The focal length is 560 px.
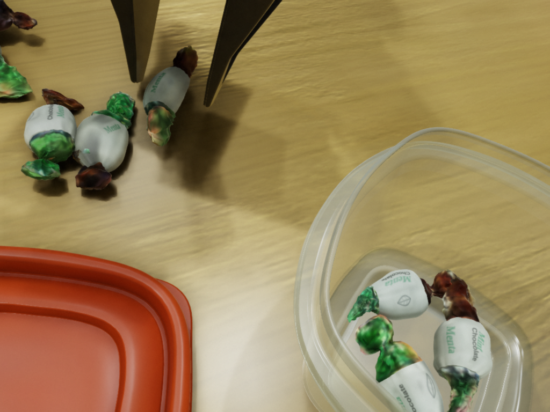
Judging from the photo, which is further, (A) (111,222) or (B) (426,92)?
(B) (426,92)

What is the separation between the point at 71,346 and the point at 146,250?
0.164 feet

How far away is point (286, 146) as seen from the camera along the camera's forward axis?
27.9 centimetres

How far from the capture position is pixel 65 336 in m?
0.194

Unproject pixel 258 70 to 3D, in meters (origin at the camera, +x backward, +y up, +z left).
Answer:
(-0.306, 0.074, 0.009)

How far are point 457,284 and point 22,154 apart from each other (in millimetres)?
191

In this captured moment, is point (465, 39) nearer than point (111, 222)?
No

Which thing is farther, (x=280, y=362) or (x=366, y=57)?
(x=366, y=57)

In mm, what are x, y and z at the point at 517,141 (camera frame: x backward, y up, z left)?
(-323, 37, -140)

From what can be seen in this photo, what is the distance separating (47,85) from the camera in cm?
26.5

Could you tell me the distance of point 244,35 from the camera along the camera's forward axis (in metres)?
0.222

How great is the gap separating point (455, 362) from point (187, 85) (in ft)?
0.555

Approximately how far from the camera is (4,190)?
228 mm

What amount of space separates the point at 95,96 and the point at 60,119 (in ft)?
0.122

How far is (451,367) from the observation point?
0.687 ft

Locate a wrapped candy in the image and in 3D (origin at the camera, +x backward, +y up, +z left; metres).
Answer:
(58, 122), at (-0.233, 0.035, 0.090)

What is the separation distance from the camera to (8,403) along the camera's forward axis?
0.586 ft

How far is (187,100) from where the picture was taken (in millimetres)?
280
